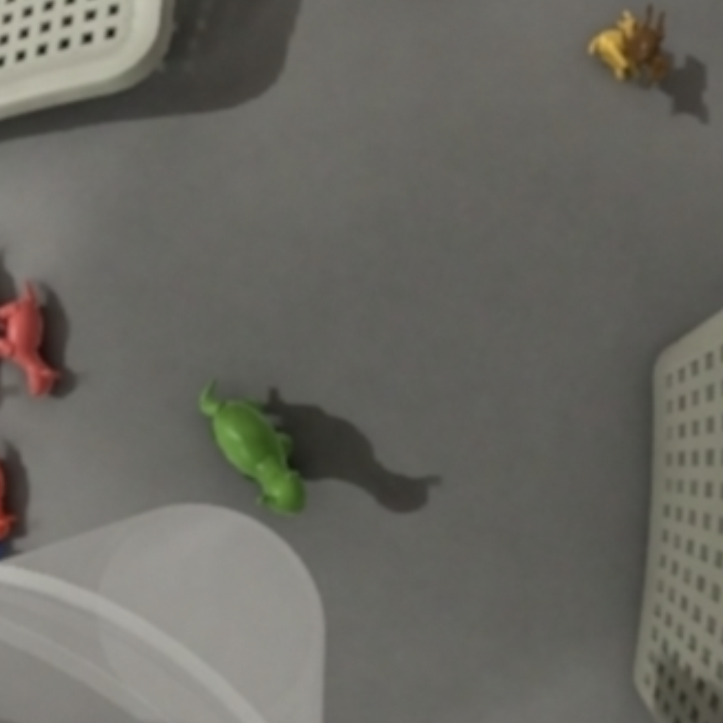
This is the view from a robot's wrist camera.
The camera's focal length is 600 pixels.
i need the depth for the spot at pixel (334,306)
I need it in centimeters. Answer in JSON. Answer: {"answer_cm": 19.2}
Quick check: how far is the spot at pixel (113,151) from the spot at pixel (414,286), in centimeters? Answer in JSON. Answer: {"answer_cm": 11.8}
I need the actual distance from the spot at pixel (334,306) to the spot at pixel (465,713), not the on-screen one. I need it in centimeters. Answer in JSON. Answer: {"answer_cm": 14.5}
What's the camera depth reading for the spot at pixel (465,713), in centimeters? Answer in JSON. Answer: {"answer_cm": 17.7}
